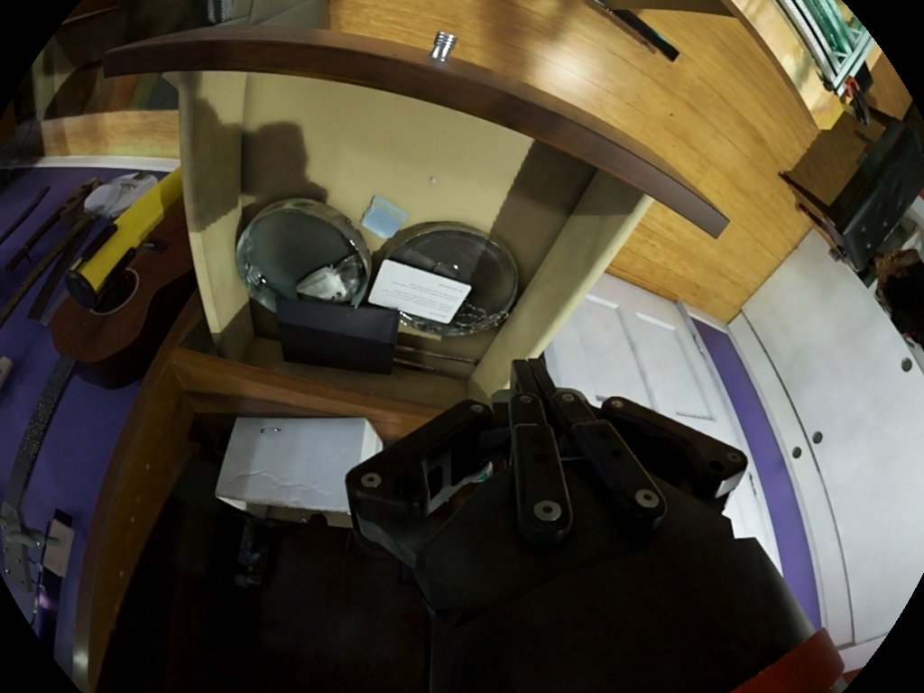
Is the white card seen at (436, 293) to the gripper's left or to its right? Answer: left
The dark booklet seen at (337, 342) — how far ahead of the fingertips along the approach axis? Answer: about 17.7 centimetres
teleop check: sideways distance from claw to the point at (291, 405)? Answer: 17.5 centimetres left
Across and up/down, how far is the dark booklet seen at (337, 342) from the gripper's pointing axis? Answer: 15.8 centimetres left and 5.0 centimetres down
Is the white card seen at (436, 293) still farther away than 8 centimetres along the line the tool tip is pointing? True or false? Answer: true
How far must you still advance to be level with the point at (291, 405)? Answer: about 8.5 centimetres
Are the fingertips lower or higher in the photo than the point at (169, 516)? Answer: higher
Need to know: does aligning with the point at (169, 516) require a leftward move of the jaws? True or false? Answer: true
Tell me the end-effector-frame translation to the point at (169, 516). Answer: 31.7 centimetres left, 16.4 centimetres down and 0.5 centimetres forward
